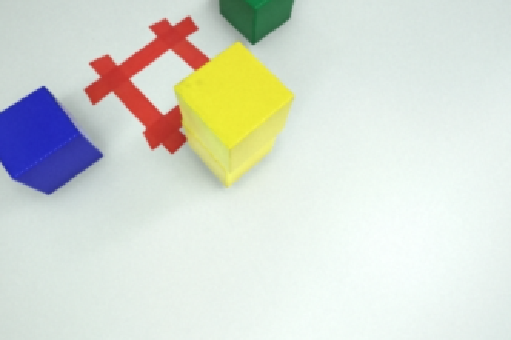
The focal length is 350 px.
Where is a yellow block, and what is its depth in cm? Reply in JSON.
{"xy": [222, 94], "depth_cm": 19.6}
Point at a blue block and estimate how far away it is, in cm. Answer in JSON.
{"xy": [37, 143], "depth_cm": 23.4}
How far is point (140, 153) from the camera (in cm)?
28.6
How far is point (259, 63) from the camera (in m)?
0.205
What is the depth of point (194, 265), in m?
0.257
